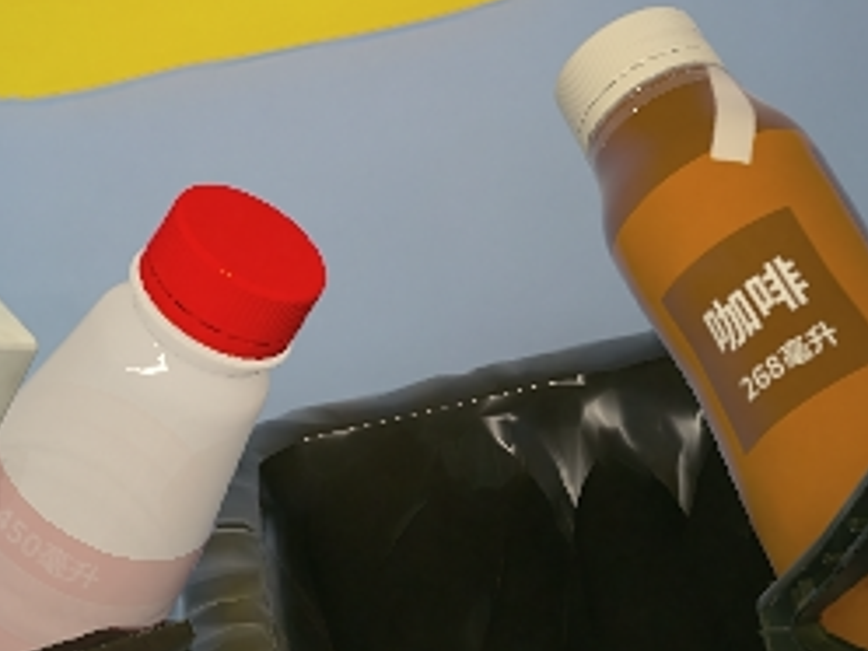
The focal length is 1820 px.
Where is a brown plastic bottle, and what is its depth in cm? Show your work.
Pixel: (778, 246)
Edges: (672, 357), (861, 217)
Apparent size = √((861 − 672)² + (357 − 217)²) = 235 px
True size ≈ 4.6 cm
Distance from the camera = focal length × true size ÷ apparent size = 1820 × 4.6 ÷ 235 = 35.6 cm
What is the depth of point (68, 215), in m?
0.740
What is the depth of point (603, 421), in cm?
66.6
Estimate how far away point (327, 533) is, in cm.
67.3
